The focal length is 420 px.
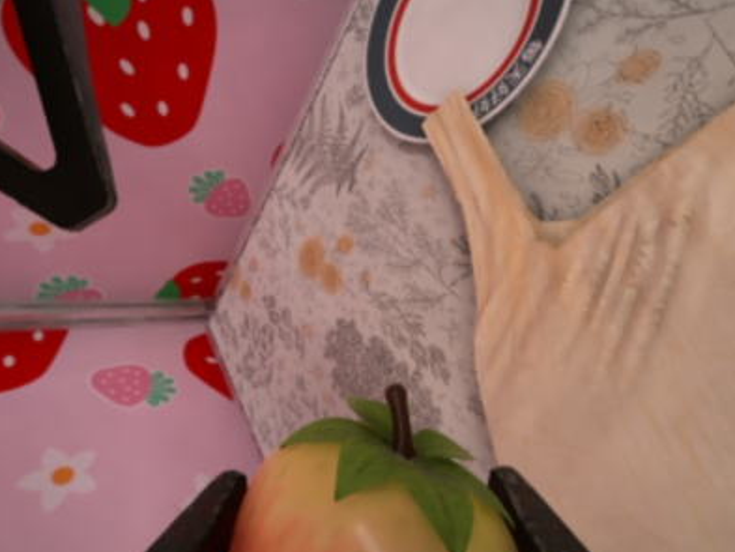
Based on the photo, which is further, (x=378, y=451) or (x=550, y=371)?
(x=550, y=371)

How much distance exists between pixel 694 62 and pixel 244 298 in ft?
1.60

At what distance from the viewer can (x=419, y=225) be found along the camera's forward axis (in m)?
0.34

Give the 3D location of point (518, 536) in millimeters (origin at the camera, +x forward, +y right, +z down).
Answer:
(73, 27, 46)

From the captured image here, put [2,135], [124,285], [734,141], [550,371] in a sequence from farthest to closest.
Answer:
[124,285] → [2,135] → [550,371] → [734,141]

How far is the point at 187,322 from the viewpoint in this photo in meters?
0.65

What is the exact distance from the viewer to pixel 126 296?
596 millimetres

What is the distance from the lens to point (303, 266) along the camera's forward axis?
457mm

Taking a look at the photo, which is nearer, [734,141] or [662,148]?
[734,141]

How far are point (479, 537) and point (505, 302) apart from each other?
19.9 centimetres

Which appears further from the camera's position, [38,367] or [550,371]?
[38,367]

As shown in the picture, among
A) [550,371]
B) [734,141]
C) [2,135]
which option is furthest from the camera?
[2,135]

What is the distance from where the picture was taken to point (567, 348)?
0.706 ft

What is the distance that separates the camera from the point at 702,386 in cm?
17.1

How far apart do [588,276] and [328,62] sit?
0.41m

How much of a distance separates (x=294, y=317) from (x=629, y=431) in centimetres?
34.4

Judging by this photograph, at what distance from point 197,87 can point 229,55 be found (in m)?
0.05

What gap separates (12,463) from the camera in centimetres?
41.3

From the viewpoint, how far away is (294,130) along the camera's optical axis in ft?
1.75

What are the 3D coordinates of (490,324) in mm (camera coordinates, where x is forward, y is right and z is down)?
(256, 77, 30)

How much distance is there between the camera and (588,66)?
10.09 inches

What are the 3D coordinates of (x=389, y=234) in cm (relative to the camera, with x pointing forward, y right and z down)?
(36.9, 2.0, -3.6)

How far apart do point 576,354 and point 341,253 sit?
25.2cm
